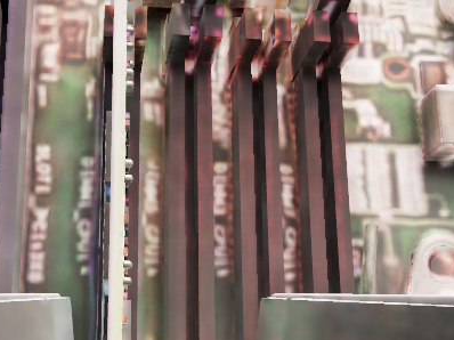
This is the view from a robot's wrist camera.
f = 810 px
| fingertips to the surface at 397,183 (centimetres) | 4.9 |
